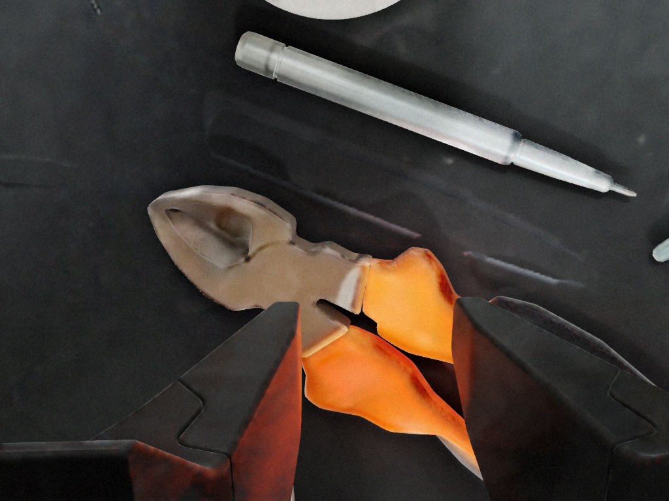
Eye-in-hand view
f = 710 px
Point 536,498 sits 0.081 metres from the camera.
The Euclidean distance from the silver precision screwdriver at 331,86 to the orange handled pliers at 196,229 measures 0.049 metres.
Point 558,383 is at a depth of 0.077 metres.
The picture puts the silver precision screwdriver at 331,86 at a depth of 0.169 metres.
The camera sees the orange handled pliers at 196,229 at a depth of 0.179 metres.
Measured in 3D, the distance from point 558,383 to point 536,498 is 0.015 metres.
The actual distance between point 522,246 and point 319,265 is close to 0.054 metres.
